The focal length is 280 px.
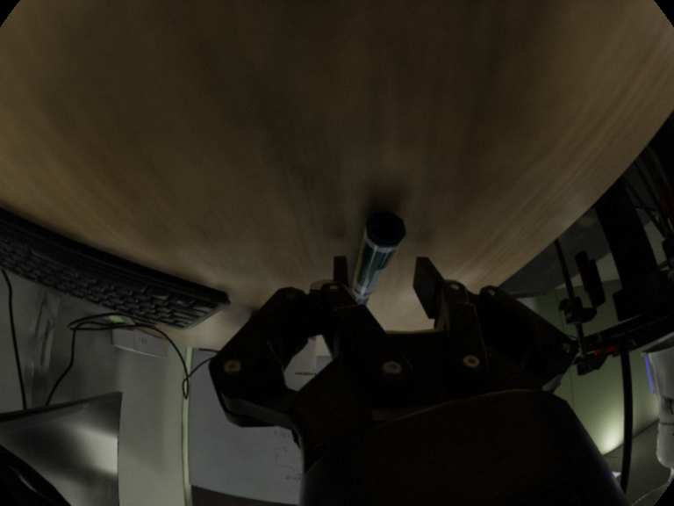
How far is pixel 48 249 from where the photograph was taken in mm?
136

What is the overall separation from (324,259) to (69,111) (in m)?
0.169

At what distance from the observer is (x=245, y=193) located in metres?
0.123

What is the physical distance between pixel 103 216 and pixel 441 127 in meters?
0.189

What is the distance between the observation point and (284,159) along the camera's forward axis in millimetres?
104

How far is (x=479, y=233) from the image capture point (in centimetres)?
15.5

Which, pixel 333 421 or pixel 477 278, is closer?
pixel 333 421

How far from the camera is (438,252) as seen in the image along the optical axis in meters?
0.179

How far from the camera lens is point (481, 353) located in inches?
3.01

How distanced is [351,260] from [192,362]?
956mm

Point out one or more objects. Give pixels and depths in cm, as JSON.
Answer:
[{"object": "black keyboard", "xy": [152, 292], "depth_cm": 20.4}, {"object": "black cable", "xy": [149, 325], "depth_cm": 47.3}, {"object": "white box", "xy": [133, 342], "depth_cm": 52.3}]

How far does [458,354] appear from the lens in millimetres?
77

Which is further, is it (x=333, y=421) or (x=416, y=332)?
(x=416, y=332)

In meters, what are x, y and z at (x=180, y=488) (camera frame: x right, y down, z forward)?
(-0.619, 0.931, 0.698)

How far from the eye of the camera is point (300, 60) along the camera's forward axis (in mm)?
66

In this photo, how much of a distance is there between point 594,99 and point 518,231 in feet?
0.336

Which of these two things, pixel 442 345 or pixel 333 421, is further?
pixel 442 345

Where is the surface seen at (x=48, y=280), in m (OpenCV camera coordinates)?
(-0.291, 0.028, 0.173)
